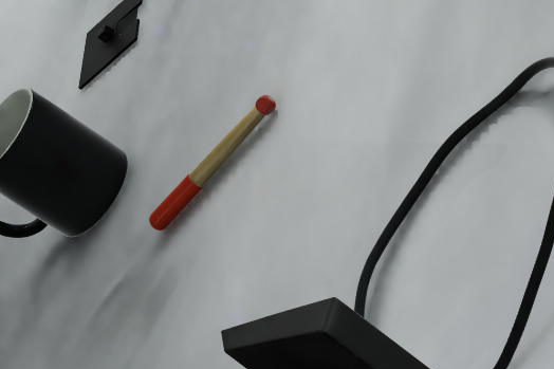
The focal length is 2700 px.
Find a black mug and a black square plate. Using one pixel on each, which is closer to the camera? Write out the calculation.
Black mug: pixel (75, 170), depth ≈ 211.3 cm
Black square plate: pixel (111, 40), depth ≈ 232.5 cm
Comparison: 211.3 < 232.5
Closer: black mug
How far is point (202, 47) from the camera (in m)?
2.17
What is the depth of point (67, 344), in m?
2.05
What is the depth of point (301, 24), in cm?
204.6
